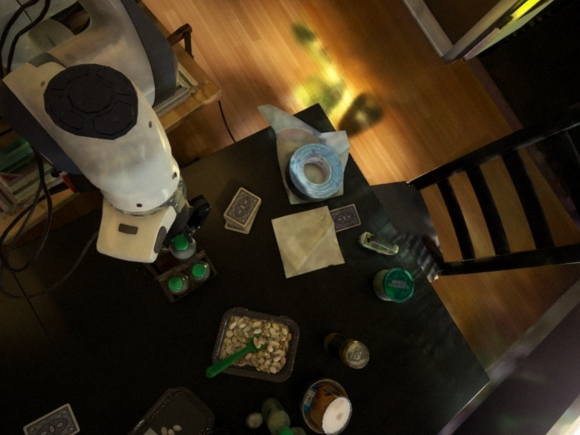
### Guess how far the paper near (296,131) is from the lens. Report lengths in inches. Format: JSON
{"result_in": 37.3}

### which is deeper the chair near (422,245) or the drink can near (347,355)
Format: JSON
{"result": "chair"}

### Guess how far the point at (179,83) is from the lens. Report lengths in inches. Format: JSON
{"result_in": 31.9}

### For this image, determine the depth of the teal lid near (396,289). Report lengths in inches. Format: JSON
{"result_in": 34.6}

